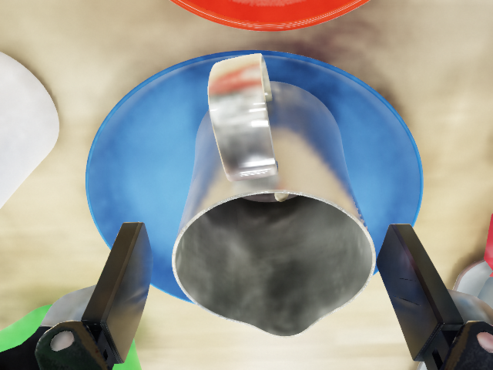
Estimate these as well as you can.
Question: How far in the gripper's pointing direction does the surface at 377,173 lie beyond the fingertips, in centimeters?
Answer: 5.9 centimeters

Question: Which would be closer to the fingertips, the surface at 320,144 or the surface at 20,72?
Answer: the surface at 320,144

Question: Which side of the fingers is the surface at 377,173 on, and how far over, in centimeters?
Answer: right by 6.8 centimeters

